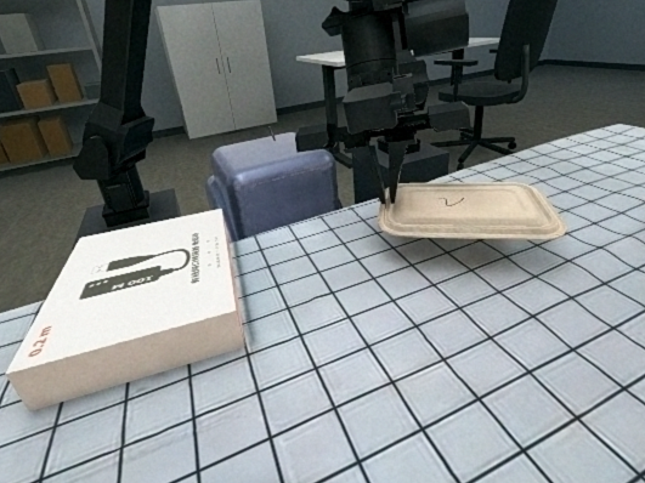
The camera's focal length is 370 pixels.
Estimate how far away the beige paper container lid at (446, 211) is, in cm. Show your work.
Physical size ≈ 18.0 cm
Edge pixels: (379, 211), (557, 211)
Size in the image = 557 - 379 = 178 px
Distance = focal length × physical size / size in the image = 370 × 18.0 / 178 = 37.4 cm
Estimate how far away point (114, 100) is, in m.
0.49
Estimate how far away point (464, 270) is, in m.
0.39
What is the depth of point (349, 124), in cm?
35.5
